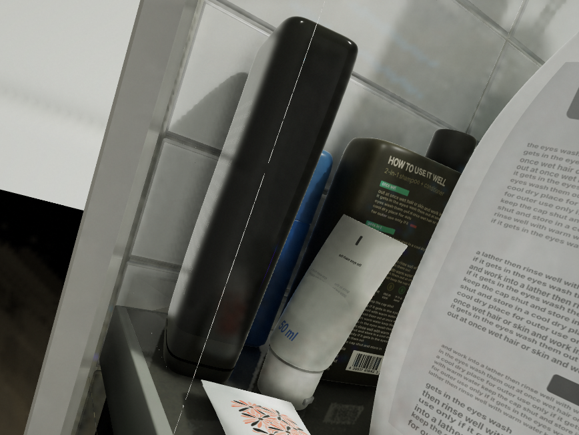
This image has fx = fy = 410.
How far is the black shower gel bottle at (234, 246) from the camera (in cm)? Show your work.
Real size ≈ 16.2 cm
Endpoints: (186, 376), (318, 24)
Size in pixels = sqrt((318 - 186)^2 + (376 - 24)^2) = 376 px
Distance = focal length * real size / size in pixels = 410 * 16.2 / 376 = 17.7 cm
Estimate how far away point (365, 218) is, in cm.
21.8
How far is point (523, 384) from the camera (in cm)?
14.3
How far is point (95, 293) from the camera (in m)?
0.254
